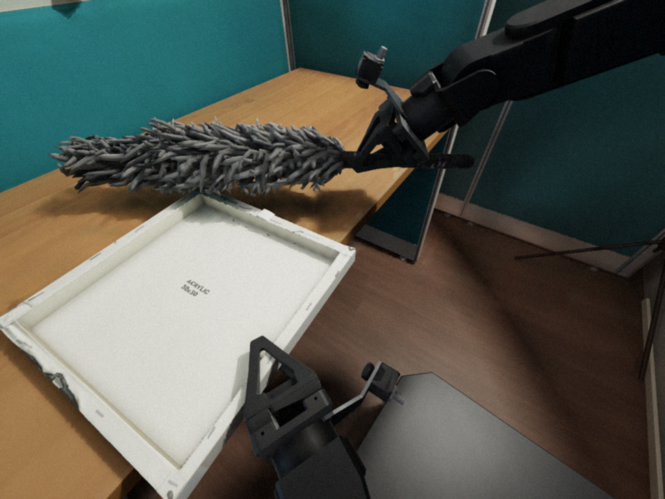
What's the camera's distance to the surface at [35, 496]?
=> 233 mm.
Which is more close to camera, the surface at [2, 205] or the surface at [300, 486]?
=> The surface at [300, 486].
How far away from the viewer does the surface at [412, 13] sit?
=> 733 mm.
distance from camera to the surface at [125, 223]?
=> 460 mm.
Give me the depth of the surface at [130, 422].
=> 262 mm.
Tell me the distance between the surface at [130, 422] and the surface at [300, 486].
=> 178 mm.
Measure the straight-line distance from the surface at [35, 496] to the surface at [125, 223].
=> 348 mm.
